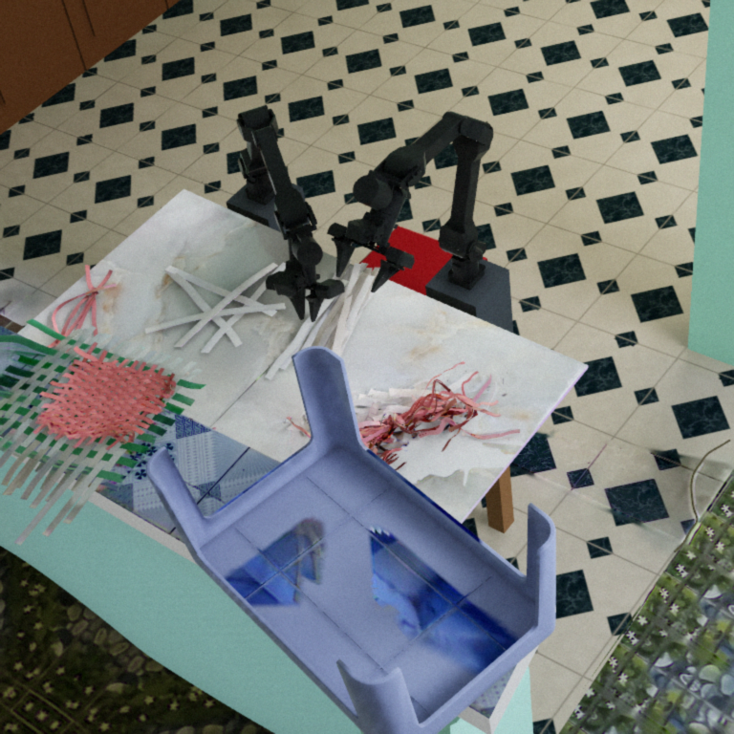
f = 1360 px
### Is the blue plastic furniture at [368, 643] at a shallower depth than the greyish-white strip offcuts at [373, 401]?
yes

### I'd like the distance from the camera to the spot at pixel [455, 281].
I'd estimate 314 cm.

### Which one is farther, camera-wise: the spot at pixel [430, 684] or the pink woven panel at [45, 418]?
That would be the pink woven panel at [45, 418].

### Is the distance from the camera to the spot at pixel [473, 192] smaller than the distance from the camera to the spot at pixel [456, 662]?
no

### Need depth of the spot at pixel [406, 728] from the camera.
It's roughly 211 cm from the lens.

### Does the spot at pixel [94, 470] sit beyond the 700 cm mark from the camera?
no

### Using depth, how far is the greyish-white strip offcuts at [373, 401] from the blue plastic furniture at [368, 643]?
The distance is about 70 cm.

